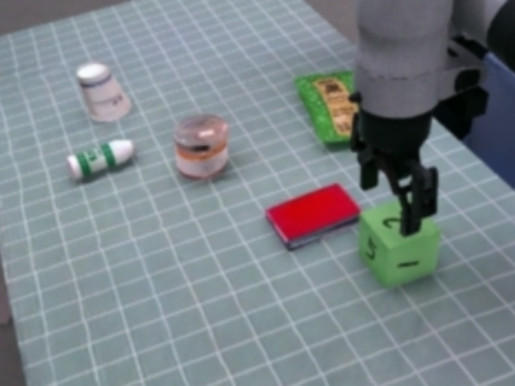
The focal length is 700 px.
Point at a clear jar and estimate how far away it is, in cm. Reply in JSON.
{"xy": [200, 163], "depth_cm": 104.1}
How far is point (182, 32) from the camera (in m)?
1.417
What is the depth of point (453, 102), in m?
0.724
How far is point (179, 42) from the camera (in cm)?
138.8
